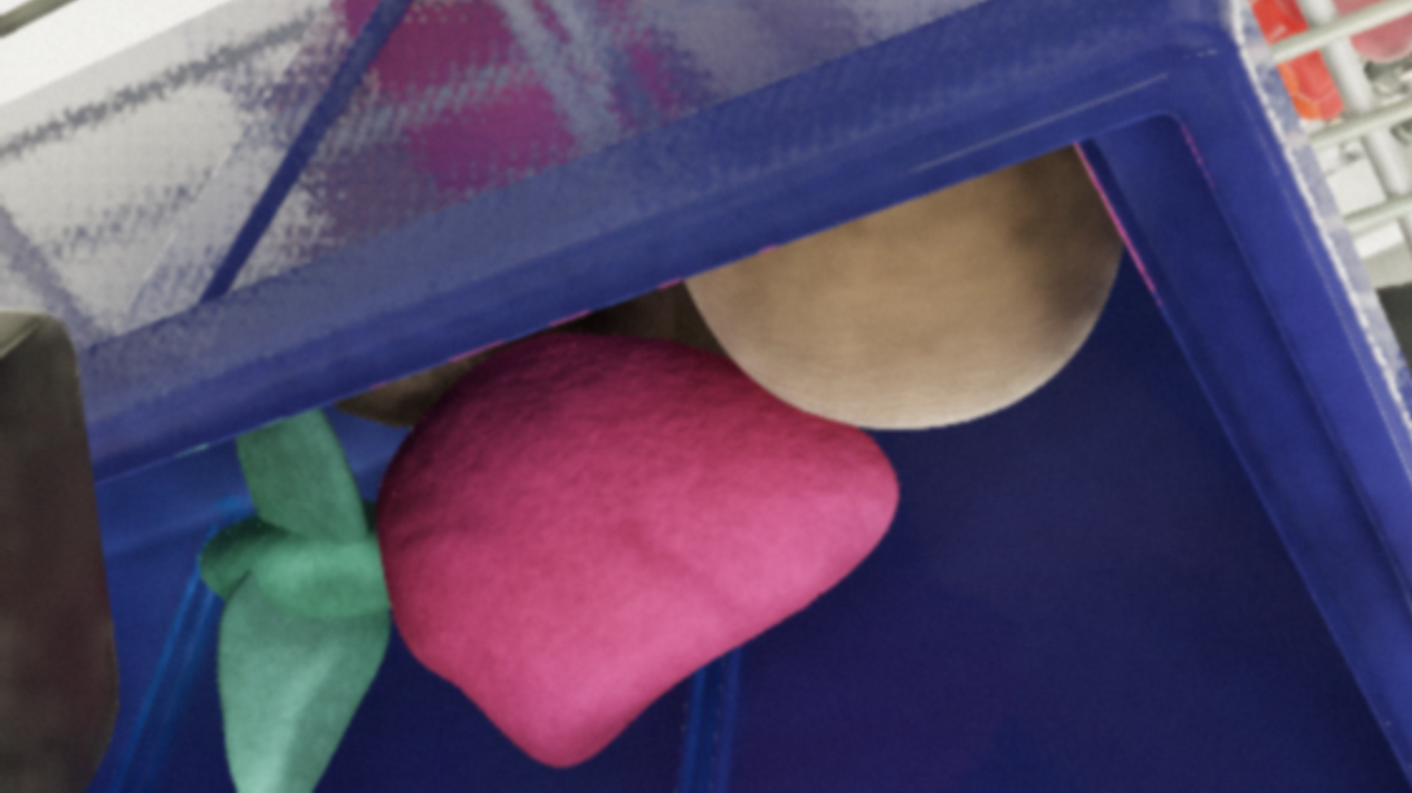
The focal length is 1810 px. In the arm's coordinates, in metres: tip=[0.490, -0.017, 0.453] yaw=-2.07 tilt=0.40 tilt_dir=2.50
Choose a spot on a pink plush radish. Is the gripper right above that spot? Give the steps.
Pink plush radish: at (602, 564)
Going straight down, the gripper lands: above the picture
Error right in the picture ≈ -0.043 m
Error up in the picture ≈ -0.125 m
Picture right, in the arm's axes = (cos(yaw), sin(yaw)) = (cos(-2.07), sin(-2.07)) = (-0.479, -0.878)
Picture up, in the arm's axes = (-sin(yaw), cos(yaw)) = (0.878, -0.479)
Move = error right × picture right + error up × picture up = -0.043 × (-0.479, -0.878) + (-0.125) × (0.878, -0.479) = (-0.089, 0.098) m
Target = tip + move = (0.490, -0.017) + (-0.089, 0.098) = (0.401, 0.081) m
Length of the move = √((-0.089)² + 0.098²) = 0.132 m
Lined up (within 0.02 m)? 0.132 ≥ 0.02, so no
